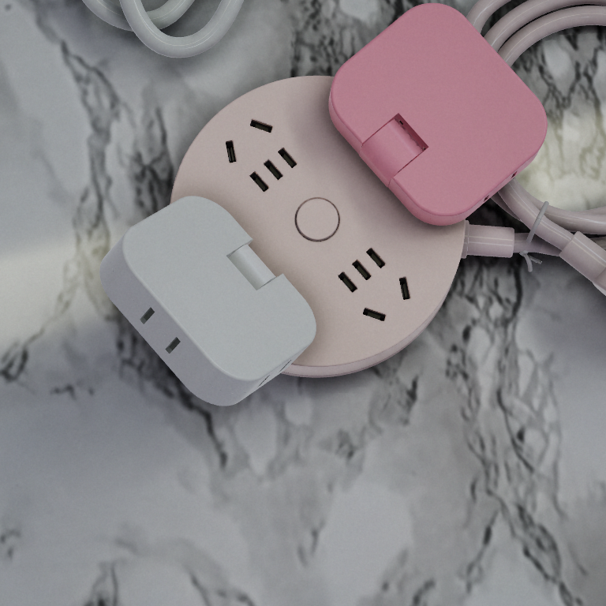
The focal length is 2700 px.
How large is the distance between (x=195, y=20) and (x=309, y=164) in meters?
0.076

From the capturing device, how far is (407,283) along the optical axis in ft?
3.006

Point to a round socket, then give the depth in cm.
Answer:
(268, 181), 92.1 cm

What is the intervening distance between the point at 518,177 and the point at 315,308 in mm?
93

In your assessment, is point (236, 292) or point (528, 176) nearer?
point (236, 292)

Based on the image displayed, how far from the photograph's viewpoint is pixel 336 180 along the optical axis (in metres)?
0.921

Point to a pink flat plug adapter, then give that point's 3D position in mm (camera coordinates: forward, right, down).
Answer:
[419, 71], at (911, 39, -78)

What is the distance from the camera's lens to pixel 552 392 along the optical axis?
3.083 feet

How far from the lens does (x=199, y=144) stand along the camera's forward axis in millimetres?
923

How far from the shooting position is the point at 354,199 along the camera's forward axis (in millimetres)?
920

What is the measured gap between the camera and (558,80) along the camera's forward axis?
3.140ft

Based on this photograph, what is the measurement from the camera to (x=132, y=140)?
951mm

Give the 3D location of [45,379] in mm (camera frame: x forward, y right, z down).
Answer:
(938, -89, 26)

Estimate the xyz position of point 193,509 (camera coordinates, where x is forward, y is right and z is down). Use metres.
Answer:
(0.931, -0.038, 0.071)

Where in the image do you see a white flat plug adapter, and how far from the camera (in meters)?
[158,275], 0.871 meters

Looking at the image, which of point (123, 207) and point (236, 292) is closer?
point (236, 292)

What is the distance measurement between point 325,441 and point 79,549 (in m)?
0.092

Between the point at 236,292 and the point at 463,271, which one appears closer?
the point at 236,292

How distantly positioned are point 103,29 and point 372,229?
12.4cm

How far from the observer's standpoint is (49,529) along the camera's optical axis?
930mm
